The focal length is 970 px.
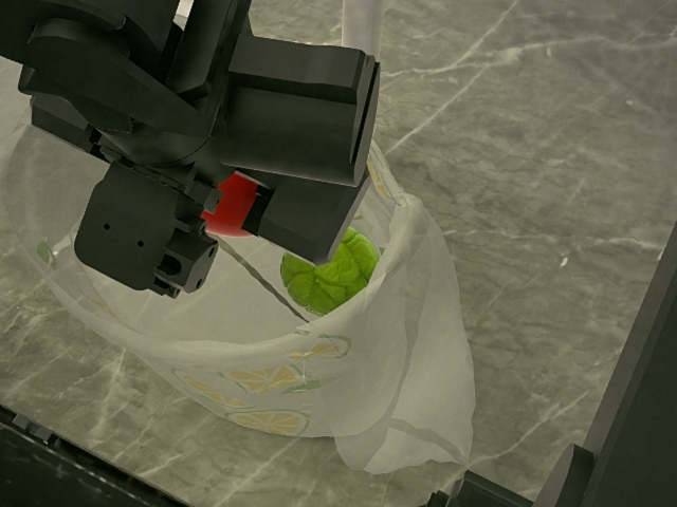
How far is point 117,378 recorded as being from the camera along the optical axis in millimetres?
684

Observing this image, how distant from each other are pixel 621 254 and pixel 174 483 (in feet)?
1.20

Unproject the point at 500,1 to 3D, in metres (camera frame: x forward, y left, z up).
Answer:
(0.819, -0.137, 0.213)

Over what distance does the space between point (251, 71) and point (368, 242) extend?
29.4cm

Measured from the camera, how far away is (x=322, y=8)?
0.81m

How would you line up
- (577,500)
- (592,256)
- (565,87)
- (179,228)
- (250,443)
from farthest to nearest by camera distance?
(565,87)
(592,256)
(250,443)
(179,228)
(577,500)

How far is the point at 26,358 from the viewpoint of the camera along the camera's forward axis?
0.69 m

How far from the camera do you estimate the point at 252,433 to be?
0.67 m

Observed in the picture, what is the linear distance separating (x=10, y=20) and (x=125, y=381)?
1.234 feet

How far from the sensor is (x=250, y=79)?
393 millimetres

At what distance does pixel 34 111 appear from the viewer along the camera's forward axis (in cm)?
53.0

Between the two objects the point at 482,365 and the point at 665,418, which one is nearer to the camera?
the point at 665,418

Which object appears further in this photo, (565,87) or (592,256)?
(565,87)

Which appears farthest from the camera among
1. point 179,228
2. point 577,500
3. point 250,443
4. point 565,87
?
point 565,87

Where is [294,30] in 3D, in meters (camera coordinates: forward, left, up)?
(0.805, 0.036, 0.185)

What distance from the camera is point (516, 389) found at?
0.68 meters

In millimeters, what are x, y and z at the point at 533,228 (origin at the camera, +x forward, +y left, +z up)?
(735, -147, 19)

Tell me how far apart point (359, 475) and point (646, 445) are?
451 millimetres

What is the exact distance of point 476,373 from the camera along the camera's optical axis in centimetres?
68.9

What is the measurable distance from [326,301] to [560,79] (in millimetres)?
289

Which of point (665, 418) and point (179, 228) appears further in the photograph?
point (179, 228)

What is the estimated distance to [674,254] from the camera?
25.3 centimetres

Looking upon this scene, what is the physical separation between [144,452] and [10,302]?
0.15 meters
